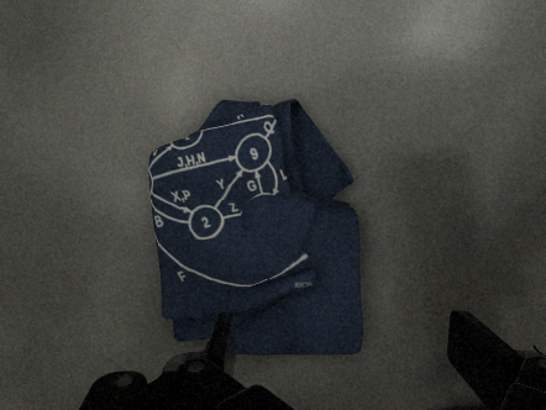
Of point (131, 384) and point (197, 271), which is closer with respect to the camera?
point (131, 384)

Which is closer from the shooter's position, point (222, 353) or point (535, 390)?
point (535, 390)

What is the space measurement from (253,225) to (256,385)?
0.750 ft

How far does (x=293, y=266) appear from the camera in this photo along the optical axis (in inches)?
12.73

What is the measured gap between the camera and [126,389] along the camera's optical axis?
99 millimetres

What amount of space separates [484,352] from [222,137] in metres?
0.237

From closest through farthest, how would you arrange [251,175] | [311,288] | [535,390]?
[535,390], [251,175], [311,288]

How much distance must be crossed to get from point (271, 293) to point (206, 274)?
56 millimetres

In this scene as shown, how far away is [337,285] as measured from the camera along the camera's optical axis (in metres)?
0.330

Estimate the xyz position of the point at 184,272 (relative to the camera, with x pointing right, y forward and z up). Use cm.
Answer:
(-7.3, 31.9, -5.5)

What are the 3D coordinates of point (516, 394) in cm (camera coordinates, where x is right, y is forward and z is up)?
(5.7, 9.1, -4.4)

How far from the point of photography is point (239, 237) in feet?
1.058

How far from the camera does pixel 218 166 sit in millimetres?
308

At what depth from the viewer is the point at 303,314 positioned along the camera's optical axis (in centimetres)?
33.7

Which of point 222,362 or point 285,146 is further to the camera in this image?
point 285,146

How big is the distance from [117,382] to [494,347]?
0.115m

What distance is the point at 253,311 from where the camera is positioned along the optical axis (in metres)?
0.338

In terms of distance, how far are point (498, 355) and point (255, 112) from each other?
0.814ft

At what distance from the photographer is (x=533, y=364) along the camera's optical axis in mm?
110

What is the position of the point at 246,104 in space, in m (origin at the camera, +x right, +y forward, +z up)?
(-0.023, 0.337, 0.088)

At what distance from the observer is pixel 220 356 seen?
0.391ft

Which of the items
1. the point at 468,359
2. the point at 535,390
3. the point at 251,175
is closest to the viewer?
the point at 535,390

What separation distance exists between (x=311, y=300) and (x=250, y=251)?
0.230 feet
